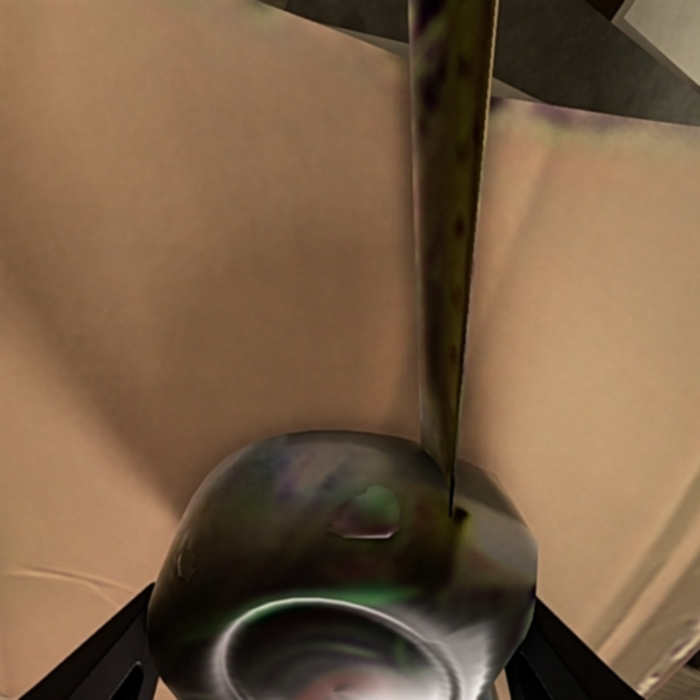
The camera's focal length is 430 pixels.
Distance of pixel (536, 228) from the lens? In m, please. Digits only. 0.082
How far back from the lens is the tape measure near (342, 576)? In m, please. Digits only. 0.073
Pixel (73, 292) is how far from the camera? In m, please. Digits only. 0.087
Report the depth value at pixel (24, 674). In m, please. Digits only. 0.143
